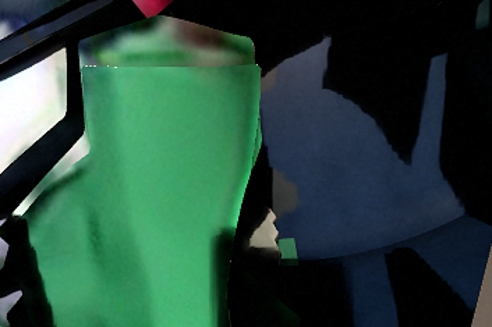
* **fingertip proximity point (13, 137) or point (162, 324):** point (162, 324)
